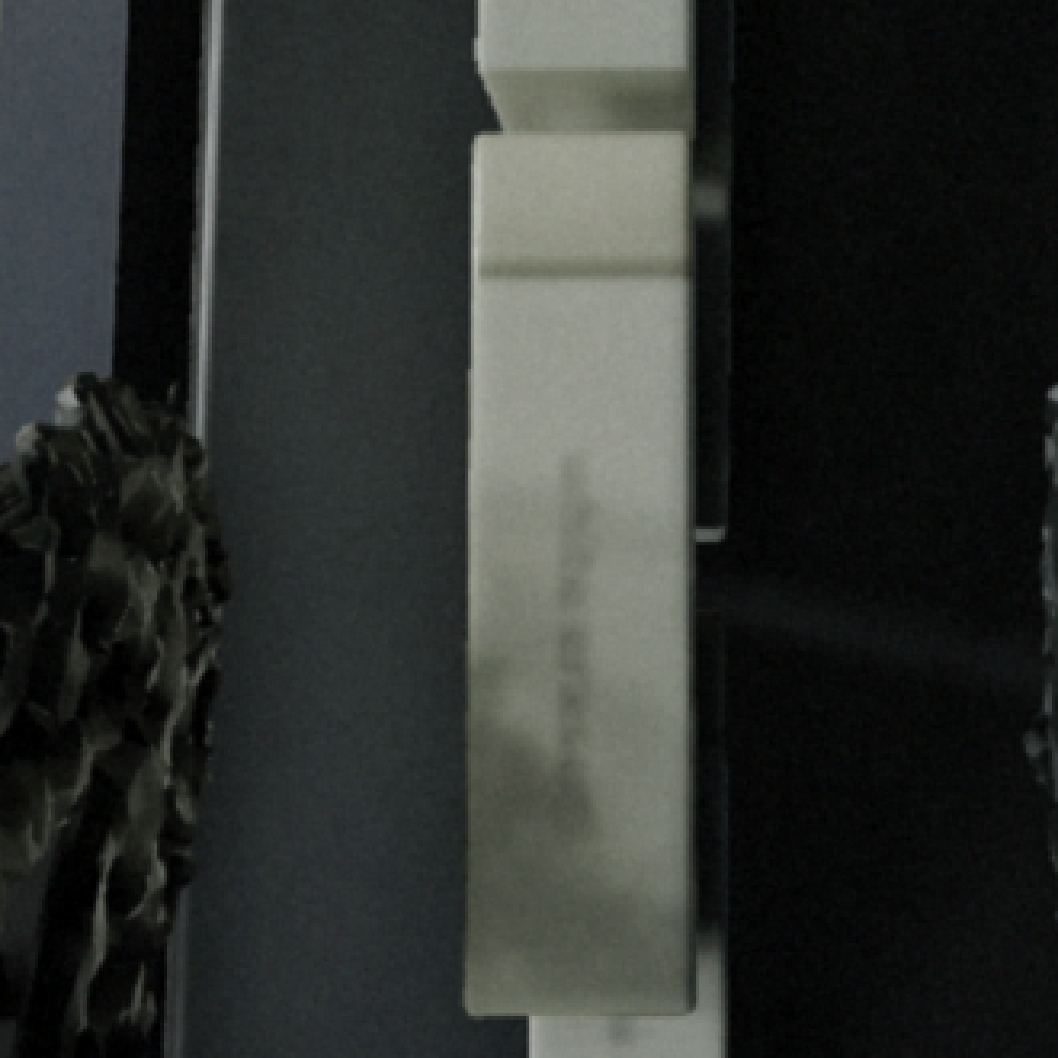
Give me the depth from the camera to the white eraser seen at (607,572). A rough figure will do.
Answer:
0.10 meters
